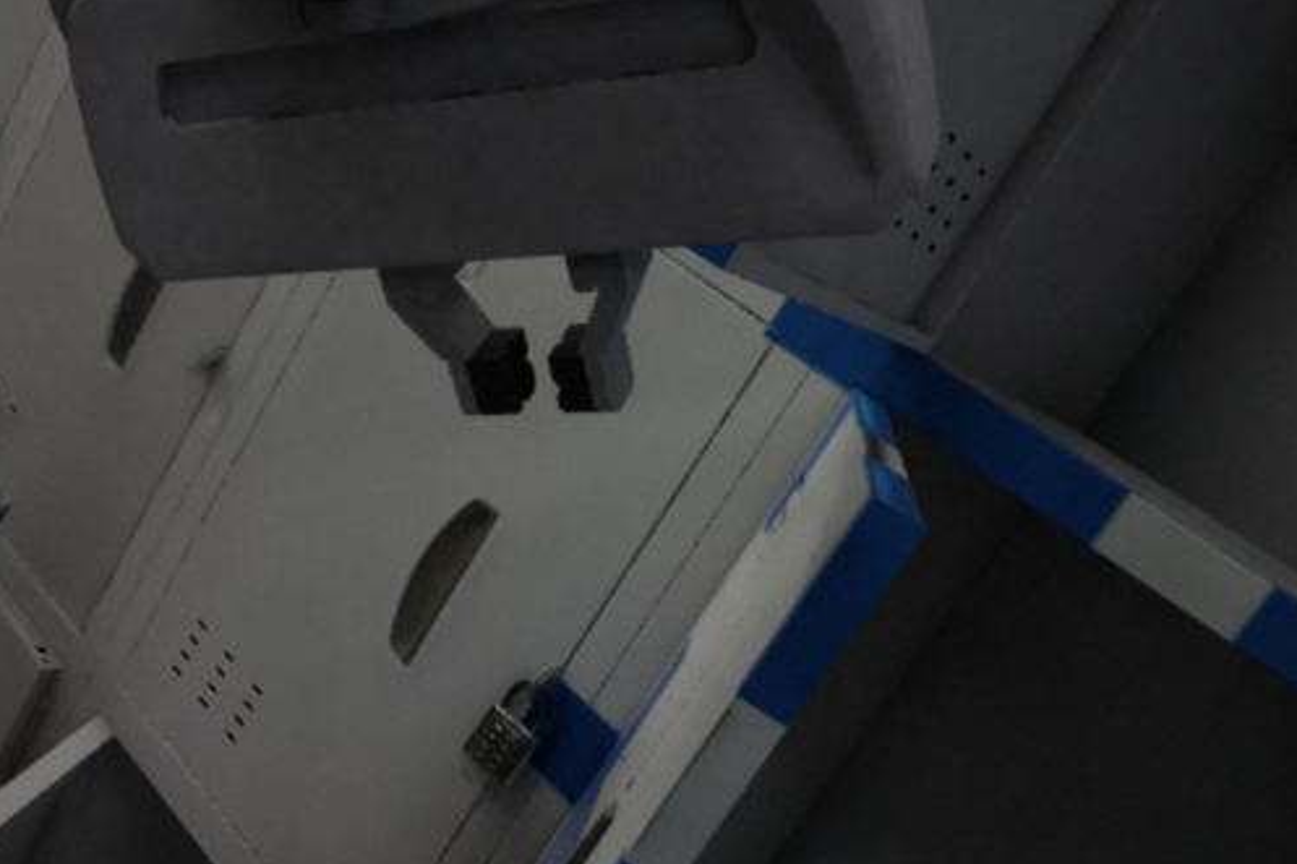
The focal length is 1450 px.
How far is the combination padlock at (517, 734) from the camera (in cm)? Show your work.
Actual size ≈ 3.6 cm
Endpoints: (485, 712), (537, 748)
Apparent size = √((537 − 485)² + (748 − 712)²) = 63 px
Depth = focal length × actual size ÷ apparent size = 1450 × 3.6 ÷ 63 = 82.9 cm
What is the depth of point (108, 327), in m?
1.06
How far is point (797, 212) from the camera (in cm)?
29.9
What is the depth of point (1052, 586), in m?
1.06
